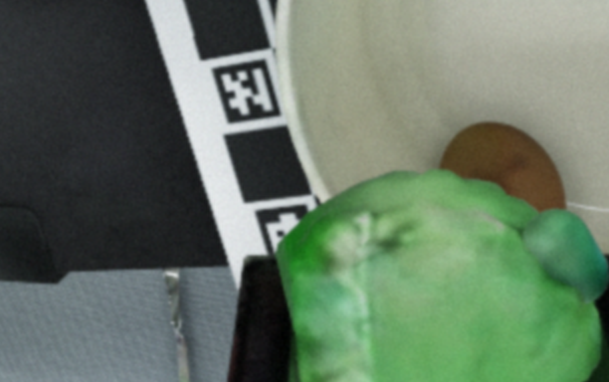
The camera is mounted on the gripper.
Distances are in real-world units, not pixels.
* **d(the spot at (290,370), the spot at (155,179)):** 25.1 cm
* **z offset the spot at (270,71) from the spot at (320,107):** 5.4 cm
* **the spot at (547,366) / the spot at (270,71) distance:** 16.4 cm
* **Distance (the spot at (547,51), the spot at (320,107)):** 6.1 cm
* **farther of the spot at (547,366) and the spot at (155,179):** The spot at (155,179)
